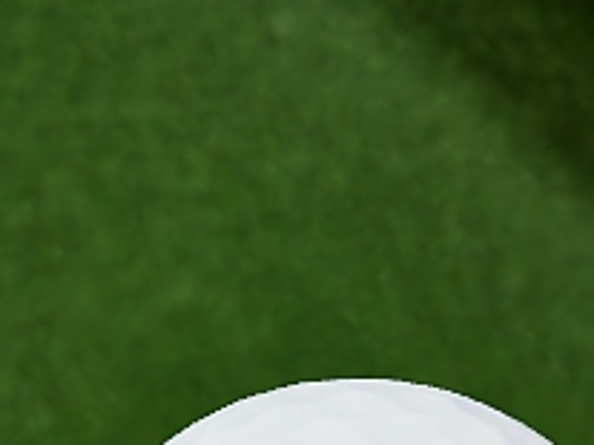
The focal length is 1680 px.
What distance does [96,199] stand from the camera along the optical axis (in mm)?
193

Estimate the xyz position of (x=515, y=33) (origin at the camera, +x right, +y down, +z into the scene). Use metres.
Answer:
(0.025, -0.022, 0.194)

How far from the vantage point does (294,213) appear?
0.19 m

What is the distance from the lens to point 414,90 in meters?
0.19

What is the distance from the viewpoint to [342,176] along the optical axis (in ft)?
0.64

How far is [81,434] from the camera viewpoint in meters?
0.19

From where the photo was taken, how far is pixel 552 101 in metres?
0.19

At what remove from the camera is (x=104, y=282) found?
0.633 feet

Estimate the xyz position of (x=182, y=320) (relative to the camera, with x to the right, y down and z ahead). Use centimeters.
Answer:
(-1.3, 1.1, 19.3)

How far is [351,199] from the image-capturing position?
19.4 centimetres

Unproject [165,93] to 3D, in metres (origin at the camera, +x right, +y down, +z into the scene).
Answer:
(-0.015, -0.015, 0.194)

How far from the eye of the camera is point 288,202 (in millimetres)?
193

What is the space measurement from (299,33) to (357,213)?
22 millimetres
